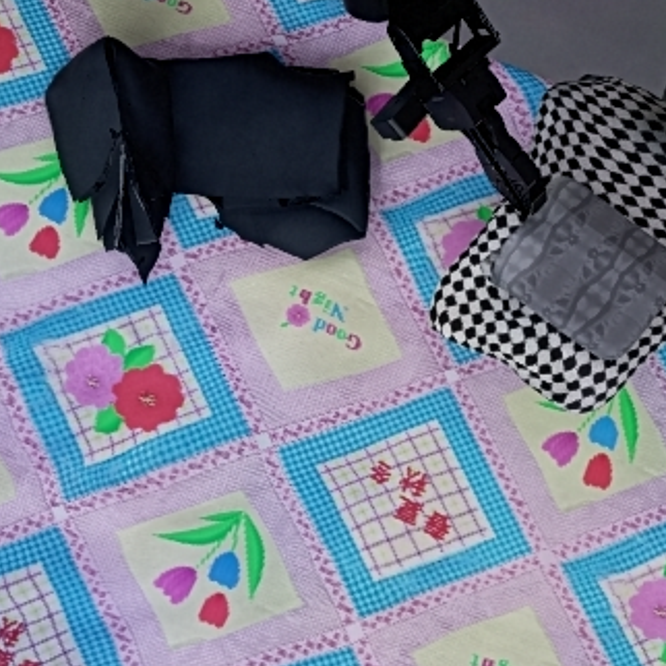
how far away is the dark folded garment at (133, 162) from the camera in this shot Roughly 7.0 ft from the viewpoint.
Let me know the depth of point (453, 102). Close to 6.5 ft.
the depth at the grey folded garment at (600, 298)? That's 6.6 ft.
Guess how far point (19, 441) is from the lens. Approximately 6.8 ft.
